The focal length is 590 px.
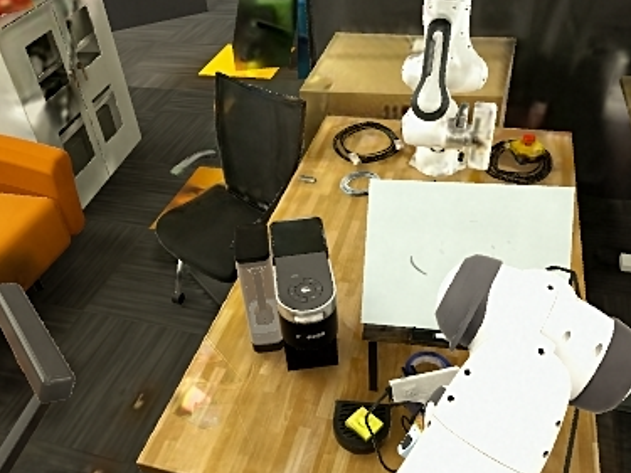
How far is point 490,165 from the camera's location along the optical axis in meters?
2.015

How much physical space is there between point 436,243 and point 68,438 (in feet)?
5.418

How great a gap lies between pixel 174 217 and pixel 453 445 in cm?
195.3

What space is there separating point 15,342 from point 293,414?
80.6cm

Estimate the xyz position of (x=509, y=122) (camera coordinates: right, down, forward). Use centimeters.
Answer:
(93.2, -55.1, 288.1)

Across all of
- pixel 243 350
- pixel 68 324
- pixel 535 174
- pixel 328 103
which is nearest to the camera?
pixel 243 350

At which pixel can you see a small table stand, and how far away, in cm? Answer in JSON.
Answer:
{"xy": [401, 332], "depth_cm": 121.2}

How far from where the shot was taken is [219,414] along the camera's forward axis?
4.323 ft

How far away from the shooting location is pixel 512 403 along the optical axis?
53.3 cm

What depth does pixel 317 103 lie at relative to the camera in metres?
2.415

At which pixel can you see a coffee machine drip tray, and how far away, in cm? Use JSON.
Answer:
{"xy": [349, 435], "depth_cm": 122.5}

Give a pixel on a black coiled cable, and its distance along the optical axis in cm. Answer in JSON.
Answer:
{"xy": [371, 123], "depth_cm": 227.8}

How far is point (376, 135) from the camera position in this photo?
222.6 cm

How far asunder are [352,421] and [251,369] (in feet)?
0.976

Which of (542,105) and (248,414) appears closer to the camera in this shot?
(248,414)

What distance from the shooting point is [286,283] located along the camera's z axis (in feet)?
3.881

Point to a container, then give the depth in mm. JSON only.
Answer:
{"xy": [254, 234], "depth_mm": 1312}

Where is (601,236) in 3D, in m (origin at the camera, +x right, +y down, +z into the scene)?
(1.342, 0.000, 2.815)

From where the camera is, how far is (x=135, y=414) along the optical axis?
220.8cm

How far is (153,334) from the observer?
8.265 ft

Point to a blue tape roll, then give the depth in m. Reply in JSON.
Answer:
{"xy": [418, 359], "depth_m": 1.316}

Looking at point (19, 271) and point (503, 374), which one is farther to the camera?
point (19, 271)
